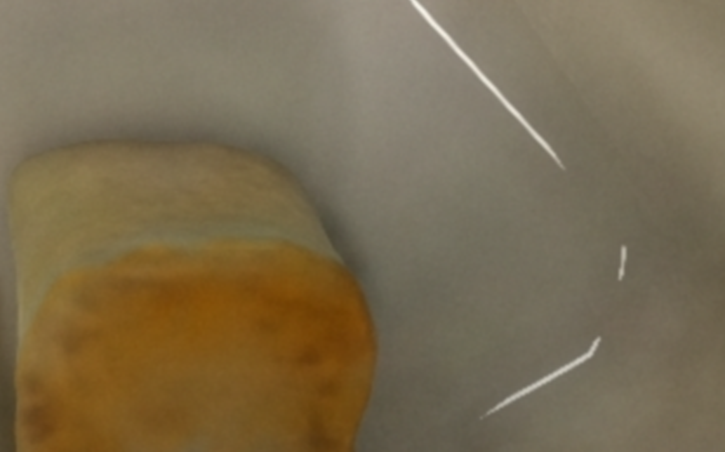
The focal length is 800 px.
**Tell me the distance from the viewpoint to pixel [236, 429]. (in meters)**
0.117 m

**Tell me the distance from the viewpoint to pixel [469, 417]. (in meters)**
0.172 m

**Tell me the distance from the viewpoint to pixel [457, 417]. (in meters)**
0.172 m

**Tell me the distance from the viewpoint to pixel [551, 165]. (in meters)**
0.148 m

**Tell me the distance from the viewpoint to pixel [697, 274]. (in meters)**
0.157 m

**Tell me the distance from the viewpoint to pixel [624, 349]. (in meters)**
0.167 m

